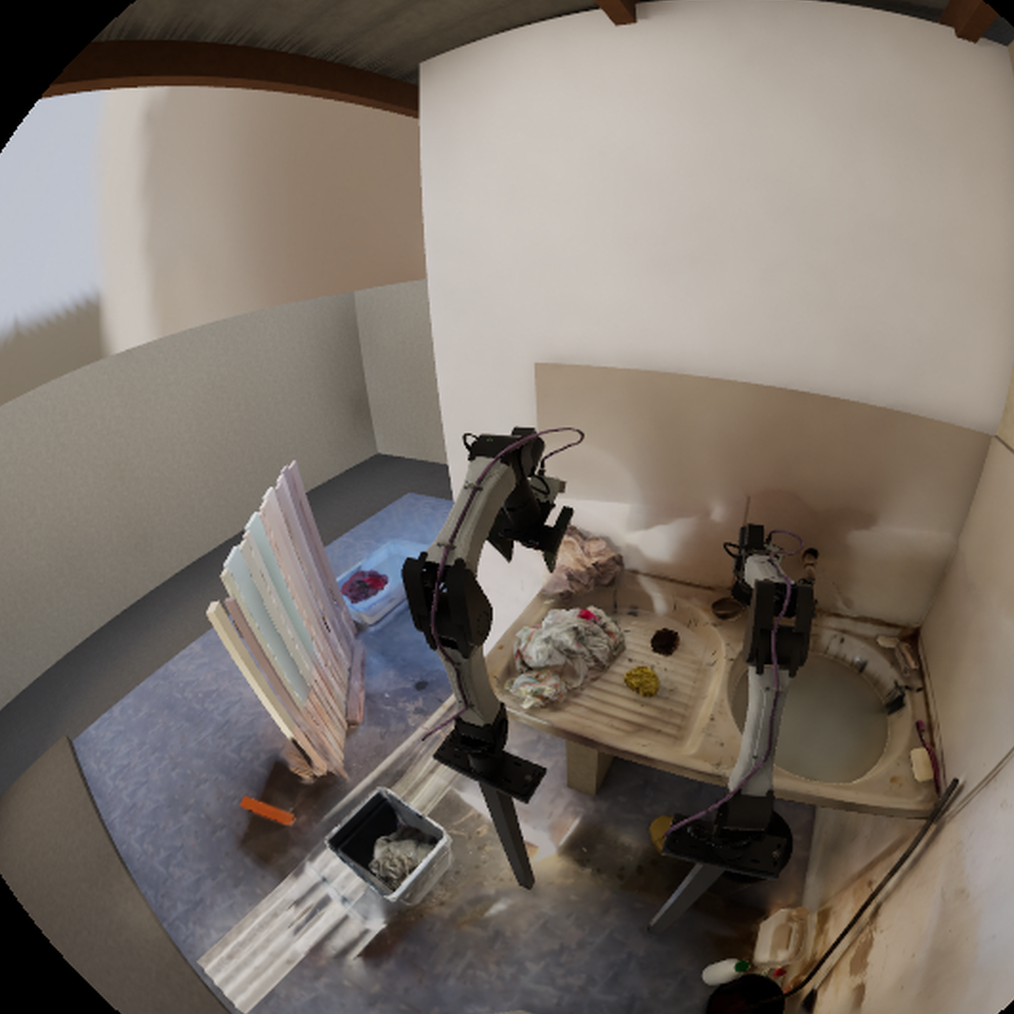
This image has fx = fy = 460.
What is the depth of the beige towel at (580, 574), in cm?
123.6
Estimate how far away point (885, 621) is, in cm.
97.1
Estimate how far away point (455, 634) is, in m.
0.56
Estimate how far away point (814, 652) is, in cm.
105.4
